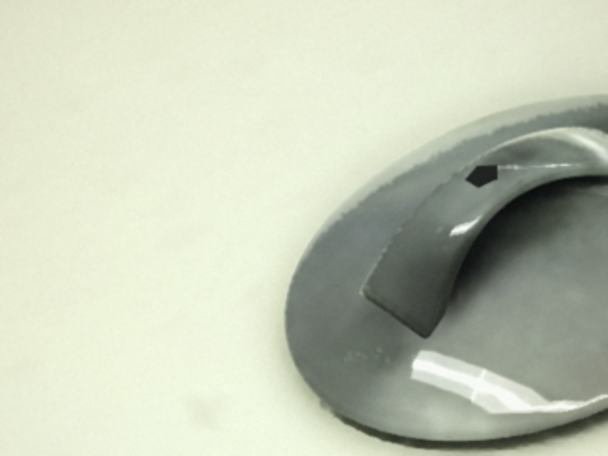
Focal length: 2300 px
Operator: Estimate the real-world distance between the point at (352,223) and the point at (545,324). I need it in centimetres.
Robot: approximately 5 cm
Operator: How far apart are the small silver lid at (539,255) and the point at (485,358) in real space, point to point? I need it in centimetres.
Robot: approximately 2 cm
Operator: Find the depth of the small silver lid at (539,255). I need it in centimetres.
Robot: approximately 34 cm
Operator: How far away does the point at (485,358) sit from the point where this was shot? I need it in centimetres.
Robot: approximately 33 cm
Operator: Quick check: how far is the point at (77,392) from the point at (247,415)? I need it in centimetres.
Robot: approximately 3 cm
Operator: The point at (77,392) is less than 80 cm from camera, true? (Y/N)
Robot: Y
Operator: I need to know: is the point at (462,28) nearer the camera than the point at (545,324) is? (Y/N)
Robot: N
Operator: What's the camera's distance to the point at (352,223)? I need it in centimetres.
Robot: approximately 36 cm
